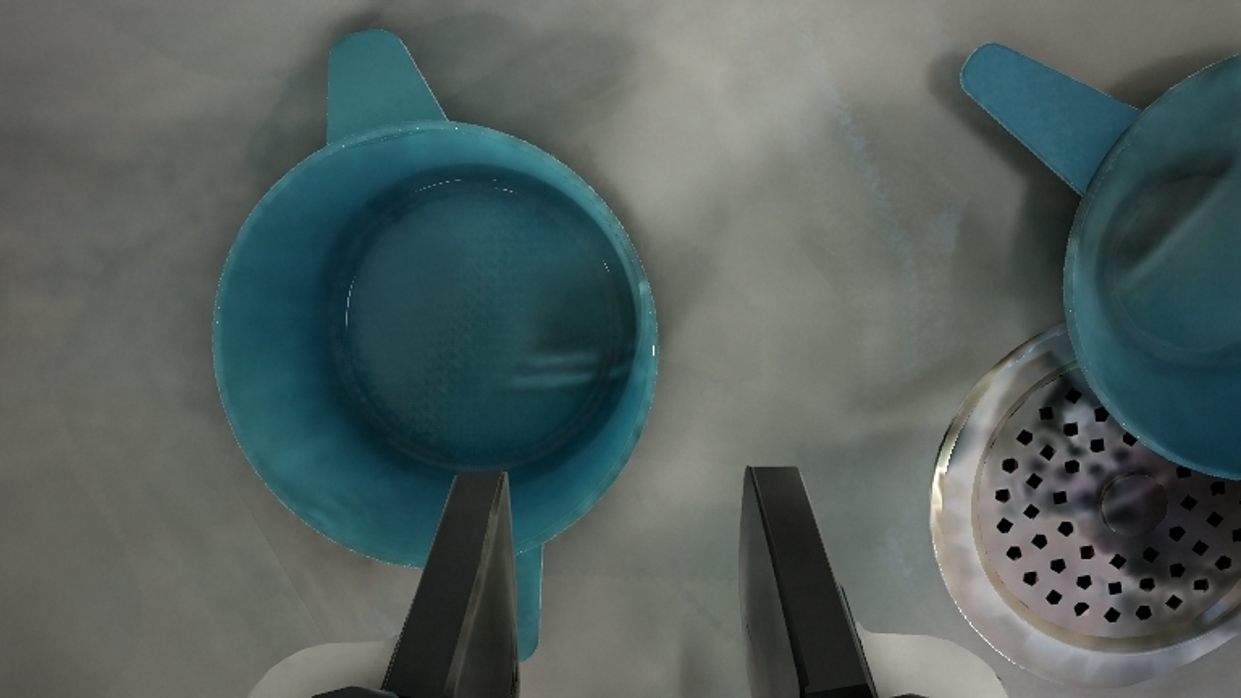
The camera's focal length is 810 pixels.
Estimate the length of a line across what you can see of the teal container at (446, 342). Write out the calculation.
Actual span ~ 9.5 cm
Edges: (237, 237), (638, 439)
Span in pixels = sqrt((638 - 237)**2 + (439 - 237)**2) = 449 px
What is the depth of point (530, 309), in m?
0.22
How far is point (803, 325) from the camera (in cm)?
22.1
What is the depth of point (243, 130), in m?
0.19
